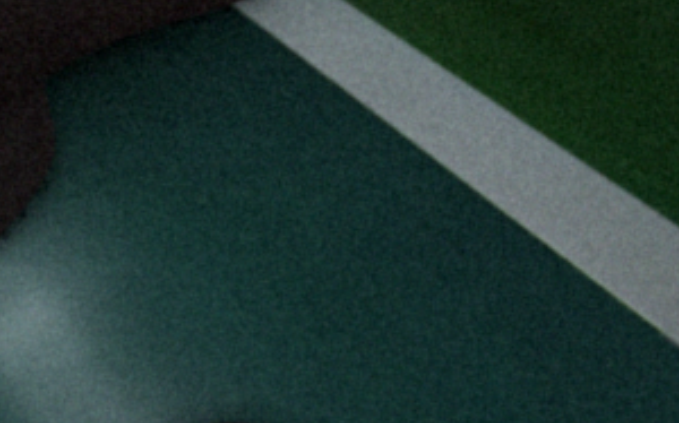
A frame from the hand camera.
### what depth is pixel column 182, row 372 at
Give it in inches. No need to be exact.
approximately 8 inches

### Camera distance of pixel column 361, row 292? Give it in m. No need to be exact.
approximately 0.22 meters

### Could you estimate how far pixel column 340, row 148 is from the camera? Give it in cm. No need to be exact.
approximately 25 centimeters

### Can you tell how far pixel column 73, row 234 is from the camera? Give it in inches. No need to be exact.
approximately 9 inches

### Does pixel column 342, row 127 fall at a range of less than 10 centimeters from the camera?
no

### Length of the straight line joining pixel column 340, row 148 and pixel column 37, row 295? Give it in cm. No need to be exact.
approximately 12 centimeters

